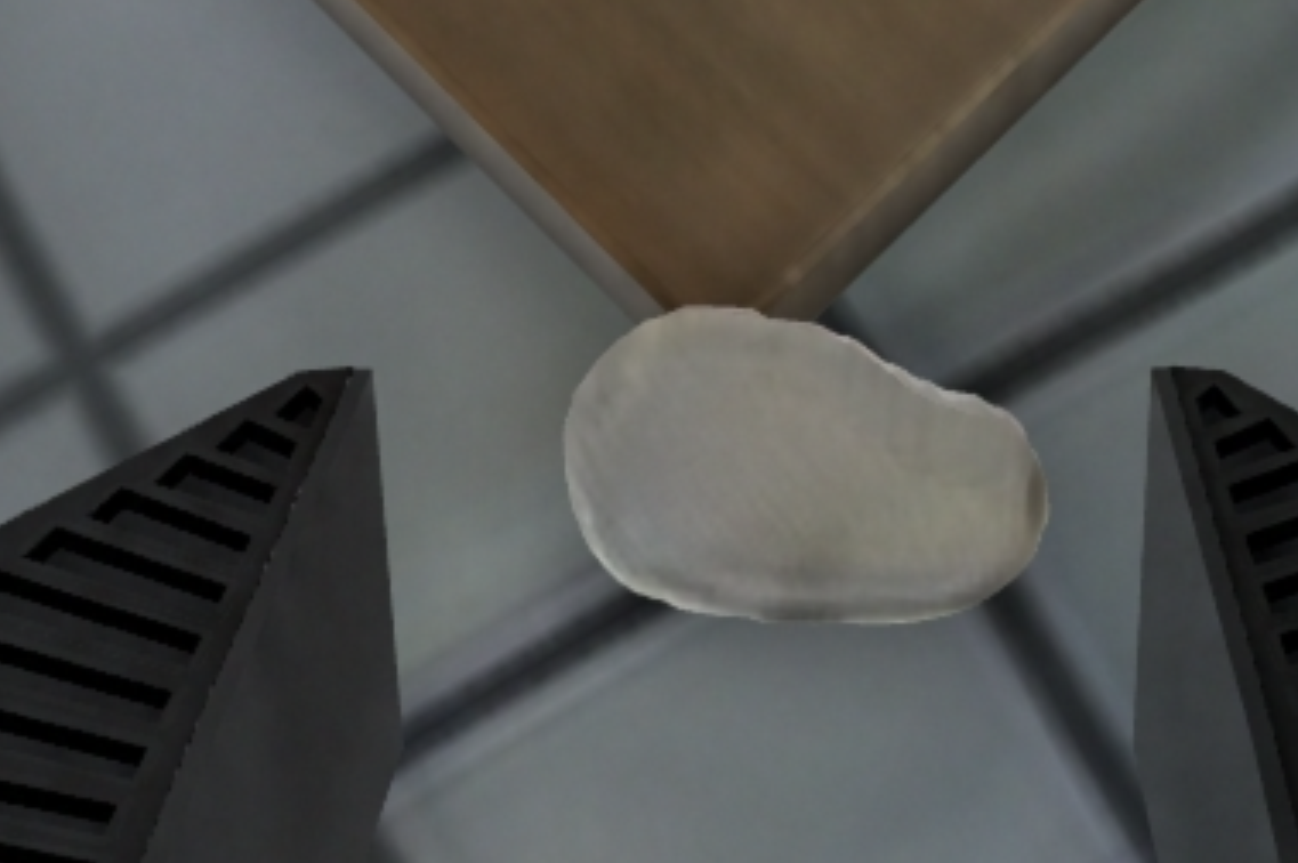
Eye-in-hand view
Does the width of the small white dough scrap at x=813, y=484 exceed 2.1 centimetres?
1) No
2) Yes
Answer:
2) Yes
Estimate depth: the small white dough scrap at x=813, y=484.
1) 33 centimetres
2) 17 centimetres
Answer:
2) 17 centimetres
